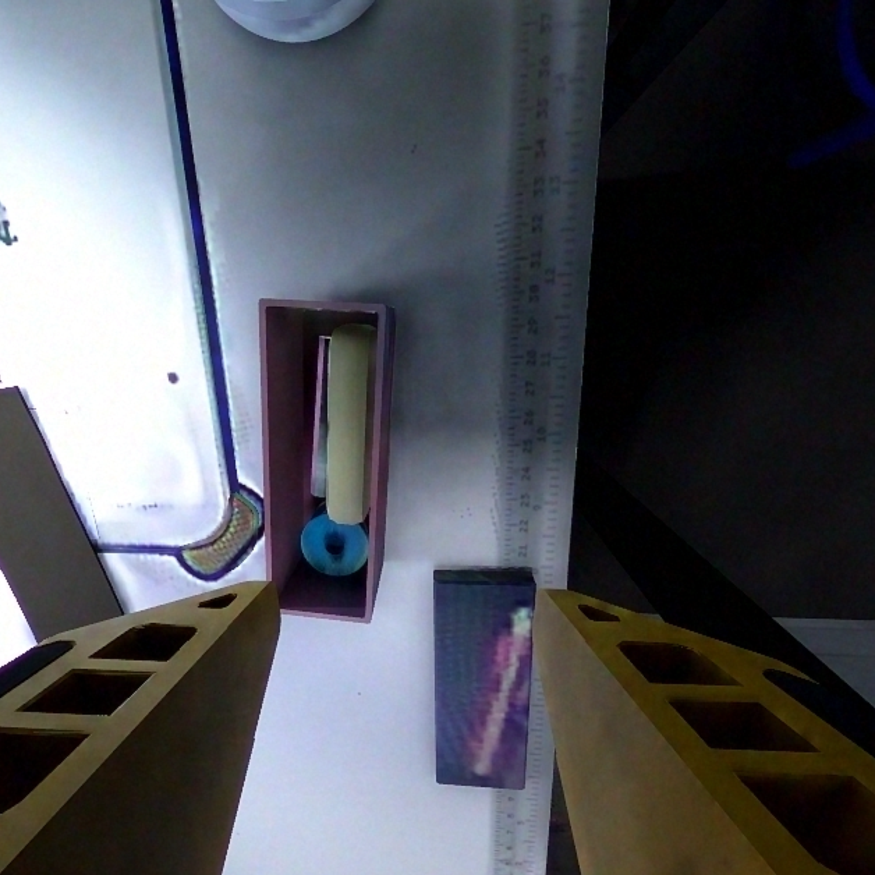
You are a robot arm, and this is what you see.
### Does the spot at (32, 590) lie left or right of the jaws? Tell me briefly.
From what I can see, left.

### Are my fingertips within 51mm of the spot at (307, 443)? Answer yes or no.
no

### Does the end effector need a leftward or rightward shift to align with the spot at (799, 656)? Tell me briefly.
Right, no doubt.

### Forward gap along the gripper's axis between gripper tips and the spot at (799, 656)? Tell me briefly.
131mm or so.

### how much further does the gripper need to advance to be level with the spot at (32, 590)
Tell me briefly.
About 65mm.

